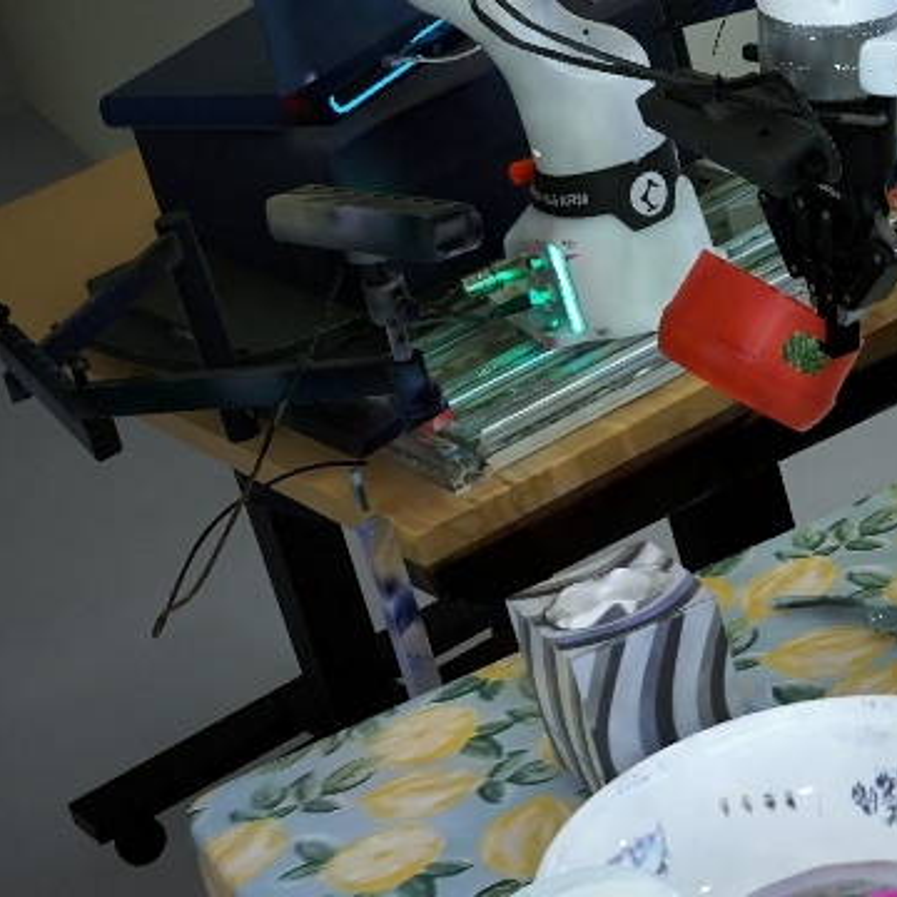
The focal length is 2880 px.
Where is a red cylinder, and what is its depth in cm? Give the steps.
Position in the image: (726, 327)
Edge pixels: (673, 296), (838, 391)
Span in the image = √((838 − 673)² + (391 − 296)²) = 190 px
Real span ≈ 11.8 cm
Depth = focal length × real span / span in the image = 2880 × 11.8 / 190 = 178.9 cm
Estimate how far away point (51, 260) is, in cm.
301.0
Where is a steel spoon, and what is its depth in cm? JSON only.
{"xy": [888, 624], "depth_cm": 204.8}
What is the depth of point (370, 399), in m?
2.39
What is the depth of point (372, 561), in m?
2.25
